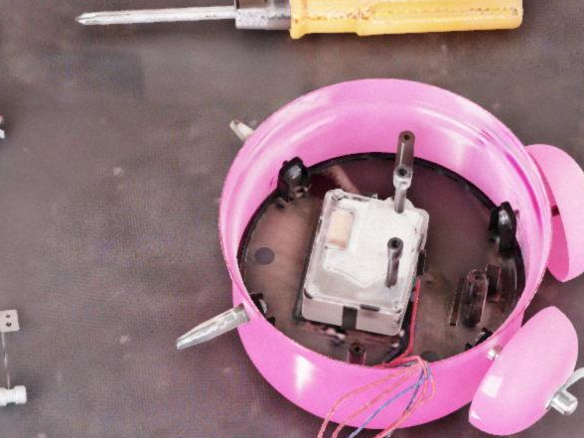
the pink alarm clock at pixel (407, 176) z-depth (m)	1.41
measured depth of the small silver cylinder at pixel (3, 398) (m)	1.42
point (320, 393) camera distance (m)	1.41
